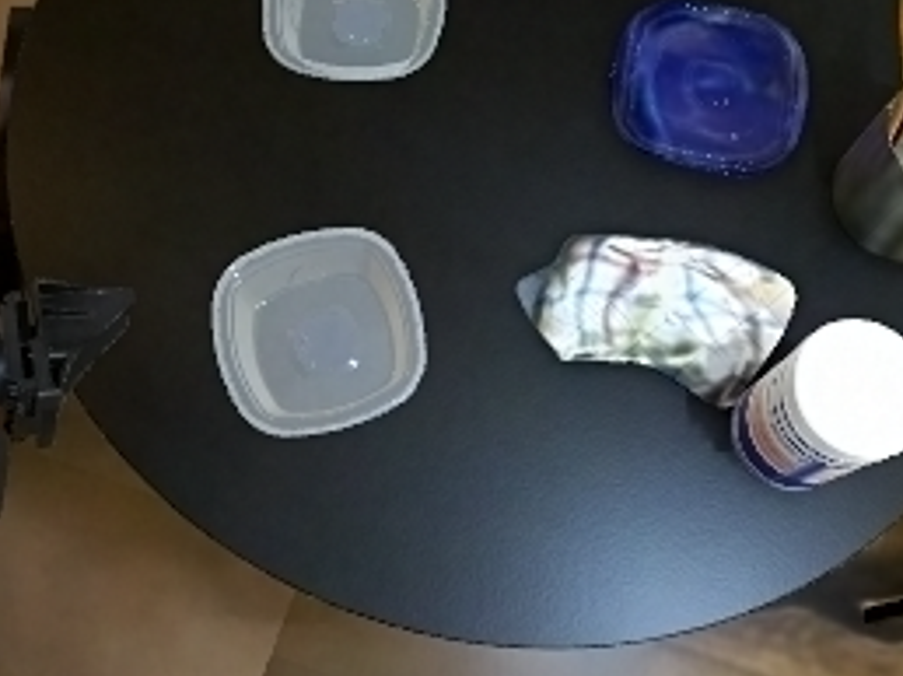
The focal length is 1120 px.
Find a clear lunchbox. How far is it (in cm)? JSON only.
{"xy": [295, 313], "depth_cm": 105.8}
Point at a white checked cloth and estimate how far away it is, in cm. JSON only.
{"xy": [663, 285], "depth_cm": 106.0}
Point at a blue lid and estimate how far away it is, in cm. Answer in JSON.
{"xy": [715, 110], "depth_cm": 114.2}
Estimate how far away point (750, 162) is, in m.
1.11
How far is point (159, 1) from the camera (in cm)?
117.9
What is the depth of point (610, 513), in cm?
100.4
